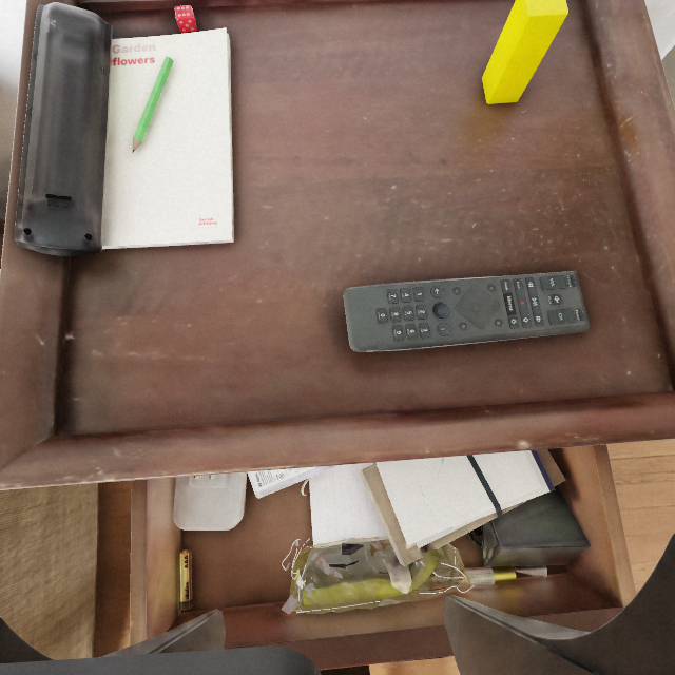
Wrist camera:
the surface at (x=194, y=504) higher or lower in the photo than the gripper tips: Higher.
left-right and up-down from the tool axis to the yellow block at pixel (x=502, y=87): Right 5.7 inches, then up 8.3 inches.
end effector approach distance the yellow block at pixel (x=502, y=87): 11.1 inches.
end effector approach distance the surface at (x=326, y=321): 8.1 inches.
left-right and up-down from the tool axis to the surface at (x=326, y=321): Right 0.1 inches, then up 1.6 inches.
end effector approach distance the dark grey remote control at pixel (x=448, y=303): 7.4 inches.
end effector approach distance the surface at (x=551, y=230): 9.4 inches.
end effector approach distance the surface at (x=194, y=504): 8.3 inches.
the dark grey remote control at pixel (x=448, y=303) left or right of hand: Right.
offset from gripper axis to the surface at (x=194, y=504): Left 4.5 inches, then down 5.0 inches.
